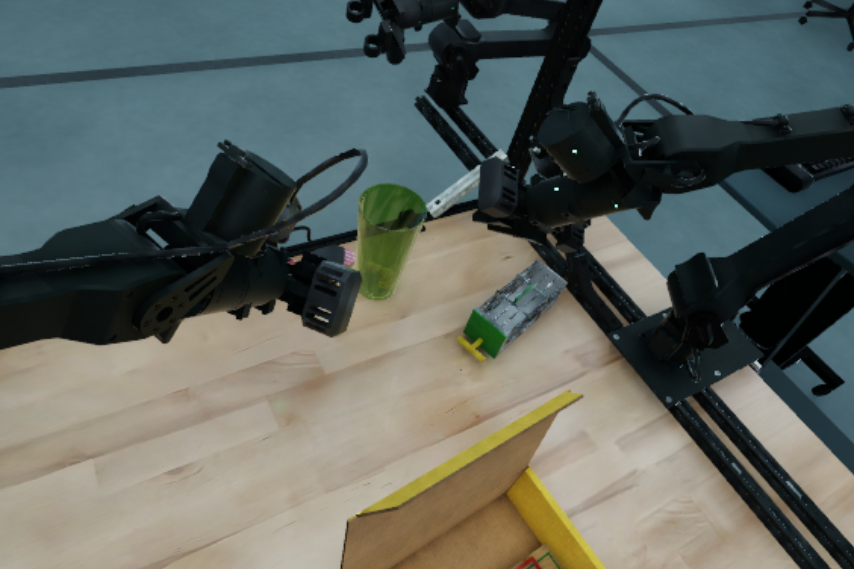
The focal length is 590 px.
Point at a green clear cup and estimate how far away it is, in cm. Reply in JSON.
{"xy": [382, 215], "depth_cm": 80.2}
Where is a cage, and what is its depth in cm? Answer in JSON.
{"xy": [538, 300], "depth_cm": 89.4}
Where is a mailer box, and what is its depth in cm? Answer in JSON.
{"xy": [398, 541], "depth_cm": 54.3}
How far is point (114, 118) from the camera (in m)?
2.221
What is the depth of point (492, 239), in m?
0.966
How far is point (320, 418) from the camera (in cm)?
71.1
